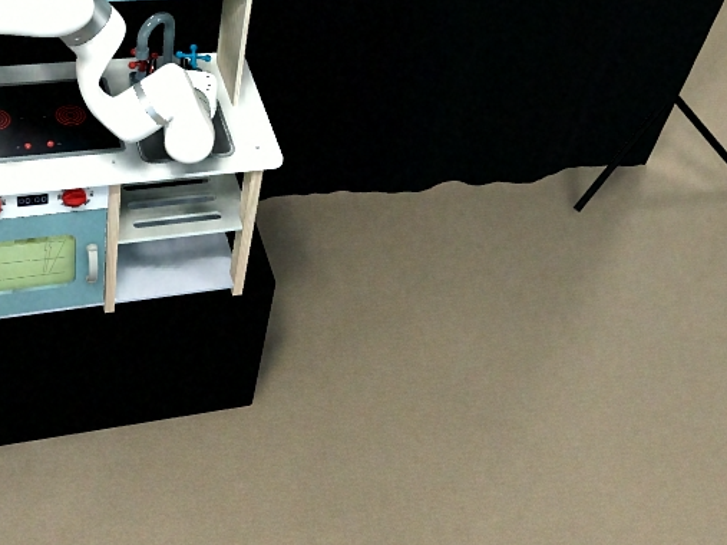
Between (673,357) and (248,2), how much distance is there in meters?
1.554

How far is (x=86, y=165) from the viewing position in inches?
82.20

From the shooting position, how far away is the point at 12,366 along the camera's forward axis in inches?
96.00

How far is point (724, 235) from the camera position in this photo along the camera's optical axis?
3.430 meters

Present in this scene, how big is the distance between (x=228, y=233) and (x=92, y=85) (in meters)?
0.742

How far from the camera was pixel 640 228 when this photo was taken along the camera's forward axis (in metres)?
3.389

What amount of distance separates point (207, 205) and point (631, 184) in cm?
157.2

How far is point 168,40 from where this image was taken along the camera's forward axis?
7.103 feet

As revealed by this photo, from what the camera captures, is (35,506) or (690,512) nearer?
(35,506)

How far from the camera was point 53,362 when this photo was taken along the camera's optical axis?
246.7cm

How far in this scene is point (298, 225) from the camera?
3177 millimetres

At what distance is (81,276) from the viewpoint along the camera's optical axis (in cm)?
226.7

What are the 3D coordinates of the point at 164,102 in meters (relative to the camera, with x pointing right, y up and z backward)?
(-0.297, 0.253, -1.900)

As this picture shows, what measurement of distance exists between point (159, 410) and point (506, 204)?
45.00 inches

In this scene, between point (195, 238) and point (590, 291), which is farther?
point (590, 291)

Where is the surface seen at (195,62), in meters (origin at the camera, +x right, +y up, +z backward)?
(-0.293, 0.368, -2.227)

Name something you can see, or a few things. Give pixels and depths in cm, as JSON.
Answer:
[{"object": "oven door", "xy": [20, 273], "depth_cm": 222.6}, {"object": "faucet spout", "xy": [169, 33], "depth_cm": 215.3}]

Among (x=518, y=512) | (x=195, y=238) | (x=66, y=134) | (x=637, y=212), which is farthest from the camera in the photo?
(x=637, y=212)
